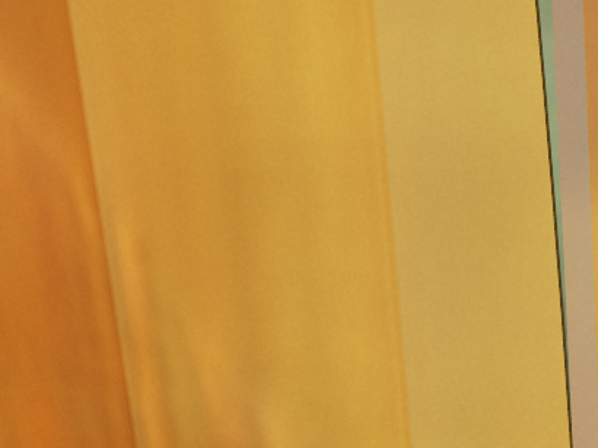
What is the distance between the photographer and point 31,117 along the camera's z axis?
0.475 ft

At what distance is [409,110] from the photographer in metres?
0.144

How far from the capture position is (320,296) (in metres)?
0.153

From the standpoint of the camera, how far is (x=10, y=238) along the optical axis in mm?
150

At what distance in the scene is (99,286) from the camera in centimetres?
15.2

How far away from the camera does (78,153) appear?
14.6cm

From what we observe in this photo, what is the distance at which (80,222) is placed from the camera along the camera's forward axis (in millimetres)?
150

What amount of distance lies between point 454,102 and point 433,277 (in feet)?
0.065

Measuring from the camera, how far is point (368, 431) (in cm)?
15.9

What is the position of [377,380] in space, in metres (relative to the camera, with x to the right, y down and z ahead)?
(0.009, 0.017, 0.157)

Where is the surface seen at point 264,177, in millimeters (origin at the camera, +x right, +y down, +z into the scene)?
(-4, -5, 147)

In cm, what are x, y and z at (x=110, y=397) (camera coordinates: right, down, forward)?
(-2.1, 1.9, 15.8)

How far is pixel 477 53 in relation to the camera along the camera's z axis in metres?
0.142
